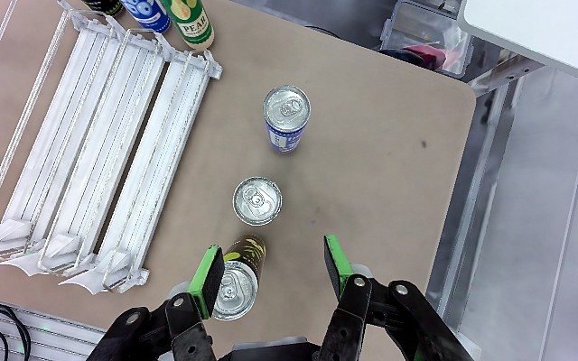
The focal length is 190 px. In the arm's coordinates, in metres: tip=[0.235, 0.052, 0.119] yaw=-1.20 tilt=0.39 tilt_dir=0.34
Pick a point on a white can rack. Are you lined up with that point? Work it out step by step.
White can rack: pixel (76, 134)
Where the gripper would land: (276, 212)
Offset right in the picture ≈ -0.311 m
Offset up in the picture ≈ 0.152 m
Picture right, in the arm's axes = (cos(yaw), sin(yaw)) = (cos(-1.20), sin(-1.20)) = (0.362, -0.932)
Picture up, in the arm's axes = (-sin(yaw), cos(yaw)) = (0.932, 0.362)
Move = offset right × picture right + offset up × picture up = -0.311 × (0.362, -0.932) + 0.152 × (0.932, 0.362) = (0.029, 0.345) m
New position = tip + move = (0.235, 0.052) + (0.029, 0.345) = (0.264, 0.397) m
Length of the move = √(0.029² + 0.345²) = 0.346 m
Lined up (within 0.02 m)? 0.346 ≥ 0.02, so no
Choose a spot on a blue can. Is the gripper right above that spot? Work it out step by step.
Blue can: pixel (292, 122)
Where the gripper would land: (276, 212)
Offset right in the picture ≈ 0.027 m
Offset up in the picture ≈ 0.113 m
Picture right, in the arm's axes = (cos(yaw), sin(yaw)) = (cos(-1.20), sin(-1.20)) = (0.362, -0.932)
Picture up, in the arm's axes = (-sin(yaw), cos(yaw)) = (0.932, 0.362)
Move = offset right × picture right + offset up × picture up = 0.027 × (0.362, -0.932) + 0.113 × (0.932, 0.362) = (0.115, 0.016) m
New position = tip + move = (0.235, 0.052) + (0.115, 0.016) = (0.350, 0.068) m
Length of the move = √(0.115² + 0.016²) = 0.116 m
Lined up (within 0.02 m)? 0.116 ≥ 0.02, so no
